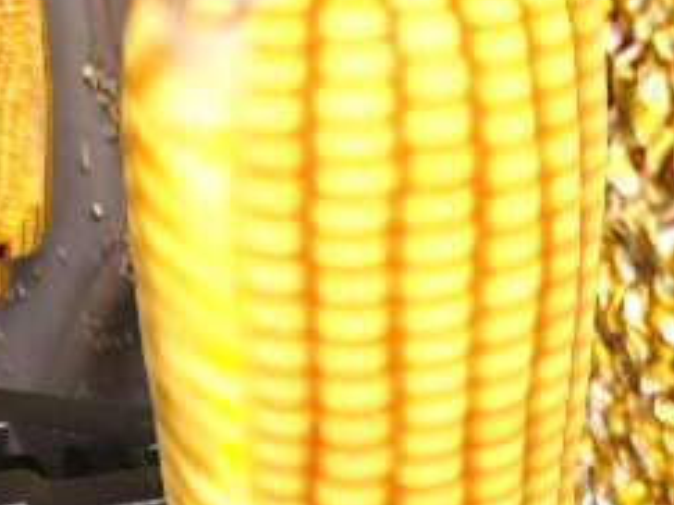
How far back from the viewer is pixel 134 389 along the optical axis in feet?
2.520

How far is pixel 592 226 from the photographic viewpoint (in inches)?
6.03

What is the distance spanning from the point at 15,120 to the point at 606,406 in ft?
1.436

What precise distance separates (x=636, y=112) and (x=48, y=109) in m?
0.467

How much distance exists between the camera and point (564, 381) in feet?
0.512

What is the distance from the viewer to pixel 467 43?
133 millimetres

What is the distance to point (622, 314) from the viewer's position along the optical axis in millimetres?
345

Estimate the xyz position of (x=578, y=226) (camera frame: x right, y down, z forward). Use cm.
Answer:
(2.7, -0.3, 14.8)

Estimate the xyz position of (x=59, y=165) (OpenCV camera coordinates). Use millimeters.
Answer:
(-157, -50, 760)

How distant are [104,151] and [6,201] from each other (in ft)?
0.216

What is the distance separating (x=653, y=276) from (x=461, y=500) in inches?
7.64

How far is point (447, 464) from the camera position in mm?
150

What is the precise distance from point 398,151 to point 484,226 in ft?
0.043

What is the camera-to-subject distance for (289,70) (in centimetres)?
13.2

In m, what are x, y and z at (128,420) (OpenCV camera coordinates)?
(-0.039, 0.032, 0.255)

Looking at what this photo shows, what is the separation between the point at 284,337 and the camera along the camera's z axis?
0.143 m

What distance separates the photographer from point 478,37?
0.435ft
